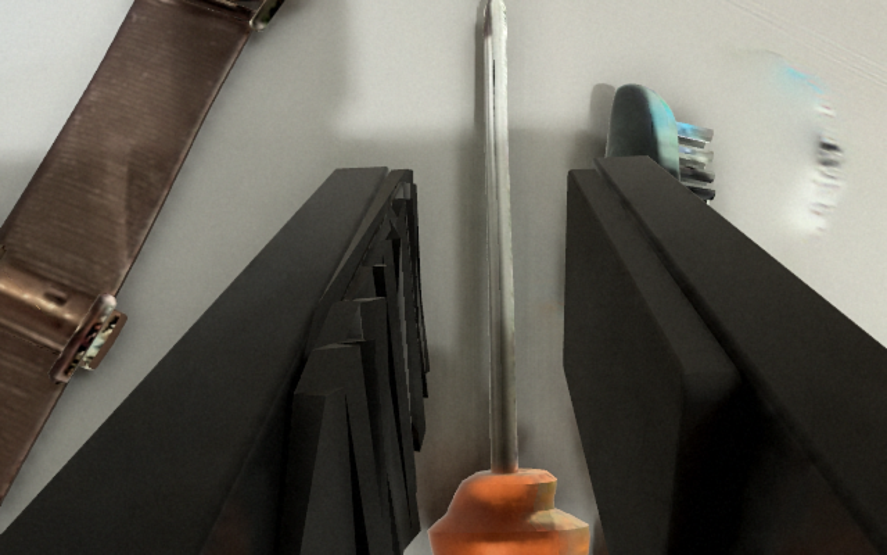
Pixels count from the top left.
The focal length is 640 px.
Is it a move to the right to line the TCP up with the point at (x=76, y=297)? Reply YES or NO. NO
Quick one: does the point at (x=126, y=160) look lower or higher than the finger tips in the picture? higher
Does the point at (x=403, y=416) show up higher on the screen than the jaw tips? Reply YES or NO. NO
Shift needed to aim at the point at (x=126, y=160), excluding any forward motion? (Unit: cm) 6 cm to the left, 1 cm up
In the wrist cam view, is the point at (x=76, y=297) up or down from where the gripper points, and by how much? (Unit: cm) 1 cm down
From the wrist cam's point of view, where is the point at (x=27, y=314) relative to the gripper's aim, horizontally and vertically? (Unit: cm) 7 cm to the left, 1 cm down
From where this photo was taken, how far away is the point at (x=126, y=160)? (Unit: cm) 11 cm
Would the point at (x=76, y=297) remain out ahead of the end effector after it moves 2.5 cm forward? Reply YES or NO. NO
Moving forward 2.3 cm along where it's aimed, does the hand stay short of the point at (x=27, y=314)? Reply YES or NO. NO
